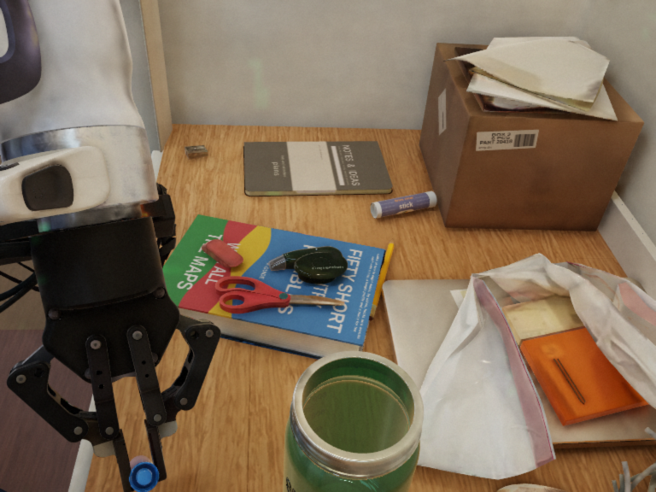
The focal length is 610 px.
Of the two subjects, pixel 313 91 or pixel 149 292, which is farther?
pixel 313 91

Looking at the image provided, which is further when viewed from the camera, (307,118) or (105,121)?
(307,118)

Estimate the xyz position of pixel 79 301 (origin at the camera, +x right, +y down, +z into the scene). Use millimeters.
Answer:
(-146, 33, 356)

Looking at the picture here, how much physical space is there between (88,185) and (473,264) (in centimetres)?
52.8

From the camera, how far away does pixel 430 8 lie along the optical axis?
34.47 inches

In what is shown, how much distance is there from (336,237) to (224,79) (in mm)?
330

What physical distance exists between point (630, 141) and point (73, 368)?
661 mm

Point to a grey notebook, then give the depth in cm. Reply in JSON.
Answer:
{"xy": [360, 165], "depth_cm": 89.6}

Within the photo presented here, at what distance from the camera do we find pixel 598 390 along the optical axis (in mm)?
586

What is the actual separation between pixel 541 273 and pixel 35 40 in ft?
1.745

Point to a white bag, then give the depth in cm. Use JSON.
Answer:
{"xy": [485, 377], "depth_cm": 57.4}

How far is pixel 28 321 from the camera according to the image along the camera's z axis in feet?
5.200

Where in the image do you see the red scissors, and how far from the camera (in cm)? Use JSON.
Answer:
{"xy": [251, 304], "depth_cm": 62.5}

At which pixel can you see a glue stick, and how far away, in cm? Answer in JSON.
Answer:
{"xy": [415, 200], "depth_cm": 82.0}

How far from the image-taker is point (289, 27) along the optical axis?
88.0cm

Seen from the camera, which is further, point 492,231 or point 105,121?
point 492,231

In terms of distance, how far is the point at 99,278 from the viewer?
14.03 inches

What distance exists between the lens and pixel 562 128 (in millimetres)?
714

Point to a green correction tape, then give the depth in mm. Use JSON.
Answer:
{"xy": [328, 260], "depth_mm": 672}

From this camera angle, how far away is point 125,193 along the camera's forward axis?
1.181 ft

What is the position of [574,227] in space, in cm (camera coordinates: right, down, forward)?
(33.2, -2.5, 81.6)

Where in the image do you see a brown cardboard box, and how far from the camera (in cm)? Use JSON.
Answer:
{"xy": [550, 161], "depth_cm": 74.4}

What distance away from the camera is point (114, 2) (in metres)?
0.370
